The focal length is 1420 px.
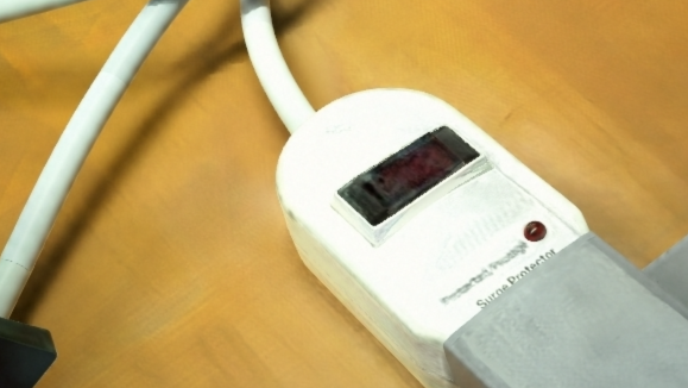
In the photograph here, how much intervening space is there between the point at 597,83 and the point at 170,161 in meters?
0.121

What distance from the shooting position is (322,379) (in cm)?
34.3

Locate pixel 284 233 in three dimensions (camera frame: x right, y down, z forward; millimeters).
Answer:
(-16, 11, 376)

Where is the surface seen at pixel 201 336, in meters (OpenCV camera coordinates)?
(-0.036, 0.036, 0.359)

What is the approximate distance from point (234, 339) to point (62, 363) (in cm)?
4.5

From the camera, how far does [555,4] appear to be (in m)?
0.414

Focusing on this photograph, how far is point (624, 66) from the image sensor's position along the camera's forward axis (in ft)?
1.285

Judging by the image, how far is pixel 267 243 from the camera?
0.375 meters

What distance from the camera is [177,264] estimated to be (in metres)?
0.376

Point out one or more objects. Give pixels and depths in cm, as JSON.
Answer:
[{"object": "white power cord", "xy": [115, 68], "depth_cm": 38.9}]

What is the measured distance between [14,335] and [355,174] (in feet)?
0.290

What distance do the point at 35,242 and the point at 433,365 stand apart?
114 mm

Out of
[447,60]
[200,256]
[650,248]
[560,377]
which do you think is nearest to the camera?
[560,377]

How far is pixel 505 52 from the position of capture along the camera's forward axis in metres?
0.404

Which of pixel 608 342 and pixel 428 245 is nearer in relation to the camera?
pixel 608 342

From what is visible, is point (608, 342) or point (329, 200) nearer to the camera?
point (608, 342)

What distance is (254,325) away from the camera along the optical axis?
35.8 cm

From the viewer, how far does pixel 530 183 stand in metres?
0.333
